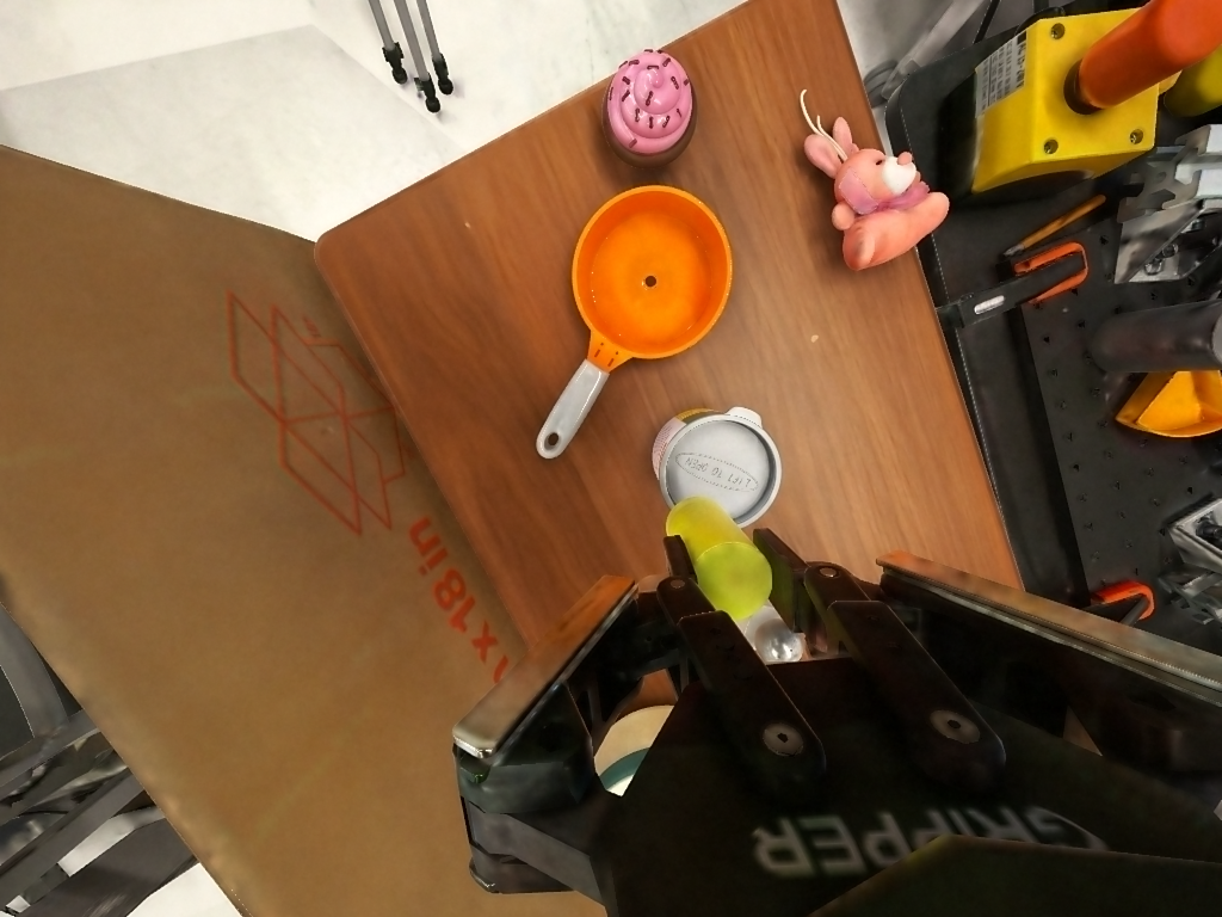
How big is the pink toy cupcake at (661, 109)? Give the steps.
True span ≈ 5.1 cm
Opposite edges: (601, 109), (698, 109)
Span in pixels = 698 - 601 = 97 px
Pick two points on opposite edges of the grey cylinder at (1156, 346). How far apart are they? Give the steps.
True span ≈ 4.2 cm
Opposite edges: (1155, 308), (1157, 372)
Span in pixels = √((1157 - 1155)² + (372 - 308)²) = 64 px
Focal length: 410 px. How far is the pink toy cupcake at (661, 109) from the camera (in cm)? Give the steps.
Depth = focal length × true span / span in pixels = 410 × 5.1 / 97 = 21.6 cm
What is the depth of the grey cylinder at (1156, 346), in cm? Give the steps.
Depth = focal length × true span / span in pixels = 410 × 4.2 / 64 = 26.9 cm
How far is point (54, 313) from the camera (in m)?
0.161
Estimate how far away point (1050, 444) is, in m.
0.313
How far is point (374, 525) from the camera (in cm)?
25.9
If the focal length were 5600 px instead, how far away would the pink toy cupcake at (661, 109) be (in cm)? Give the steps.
Depth = focal length × true span / span in pixels = 5600 × 5.1 / 97 = 294.4 cm
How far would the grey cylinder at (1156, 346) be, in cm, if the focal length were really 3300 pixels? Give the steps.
Depth = focal length × true span / span in pixels = 3300 × 4.2 / 64 = 216.6 cm
